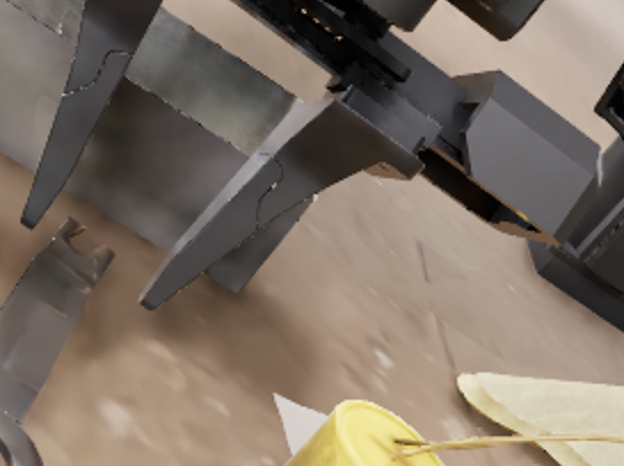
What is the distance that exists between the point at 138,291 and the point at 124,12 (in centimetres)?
11.9

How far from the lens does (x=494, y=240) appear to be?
70.3 cm

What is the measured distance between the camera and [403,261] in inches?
23.56

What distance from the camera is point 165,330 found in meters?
0.425

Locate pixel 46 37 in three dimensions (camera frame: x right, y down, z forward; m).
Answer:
(-0.081, -0.059, 0.426)

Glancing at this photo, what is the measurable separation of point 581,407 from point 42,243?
0.703 feet

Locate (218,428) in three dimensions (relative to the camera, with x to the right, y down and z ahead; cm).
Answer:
(-2.7, 5.6, 40.2)

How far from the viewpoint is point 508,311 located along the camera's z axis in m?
0.635

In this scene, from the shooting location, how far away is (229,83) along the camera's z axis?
522 millimetres

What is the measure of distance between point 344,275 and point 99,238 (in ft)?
0.429

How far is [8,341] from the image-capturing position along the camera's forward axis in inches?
14.24

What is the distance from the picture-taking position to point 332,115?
0.340 m

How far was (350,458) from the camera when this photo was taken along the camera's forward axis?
12.50 inches

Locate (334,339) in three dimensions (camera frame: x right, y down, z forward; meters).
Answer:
(0.008, 0.038, 0.496)

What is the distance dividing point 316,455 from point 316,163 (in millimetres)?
73

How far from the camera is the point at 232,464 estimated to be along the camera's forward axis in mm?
391
